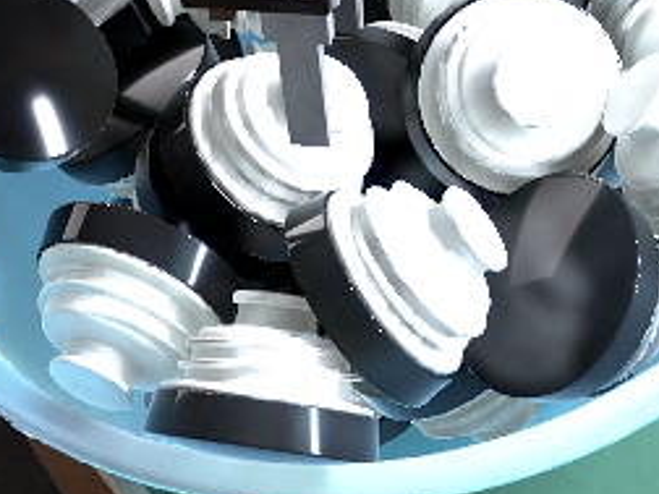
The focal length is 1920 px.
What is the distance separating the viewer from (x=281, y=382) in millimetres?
612

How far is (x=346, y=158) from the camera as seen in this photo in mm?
661

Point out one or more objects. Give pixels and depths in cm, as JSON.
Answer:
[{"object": "lid", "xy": [406, 307], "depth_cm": 61.6}]

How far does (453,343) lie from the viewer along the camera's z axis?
0.631 metres

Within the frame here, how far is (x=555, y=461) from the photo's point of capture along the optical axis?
582 millimetres

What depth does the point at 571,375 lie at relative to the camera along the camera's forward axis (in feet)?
2.043

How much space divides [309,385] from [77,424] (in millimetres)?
75

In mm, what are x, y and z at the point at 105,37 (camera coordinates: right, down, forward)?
(-86, -81, 738)

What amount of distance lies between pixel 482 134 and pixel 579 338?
0.251ft

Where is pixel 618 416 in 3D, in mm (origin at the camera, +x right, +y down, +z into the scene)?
(86, 50, 585)

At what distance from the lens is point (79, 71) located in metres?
0.708

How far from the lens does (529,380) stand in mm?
634

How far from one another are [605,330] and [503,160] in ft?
0.230

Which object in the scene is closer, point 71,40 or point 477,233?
point 477,233

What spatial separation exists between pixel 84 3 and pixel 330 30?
0.179 m

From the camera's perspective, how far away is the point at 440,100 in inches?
25.90
